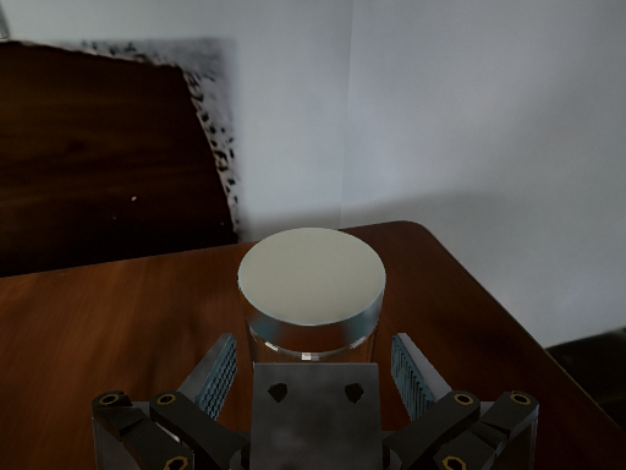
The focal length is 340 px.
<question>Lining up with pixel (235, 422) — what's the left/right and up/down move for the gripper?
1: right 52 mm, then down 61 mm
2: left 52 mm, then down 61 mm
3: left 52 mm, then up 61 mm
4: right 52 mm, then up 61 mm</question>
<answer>2</answer>
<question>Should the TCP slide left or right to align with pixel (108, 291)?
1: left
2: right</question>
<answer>1</answer>
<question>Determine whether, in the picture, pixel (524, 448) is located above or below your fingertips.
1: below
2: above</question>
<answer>1</answer>
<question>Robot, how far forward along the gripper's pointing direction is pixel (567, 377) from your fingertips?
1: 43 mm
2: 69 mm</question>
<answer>1</answer>
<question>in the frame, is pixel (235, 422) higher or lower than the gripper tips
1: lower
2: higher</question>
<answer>1</answer>
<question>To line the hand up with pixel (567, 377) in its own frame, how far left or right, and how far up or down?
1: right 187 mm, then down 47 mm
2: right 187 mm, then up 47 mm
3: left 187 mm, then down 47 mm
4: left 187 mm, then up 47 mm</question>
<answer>1</answer>
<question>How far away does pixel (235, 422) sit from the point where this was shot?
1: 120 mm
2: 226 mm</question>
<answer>2</answer>
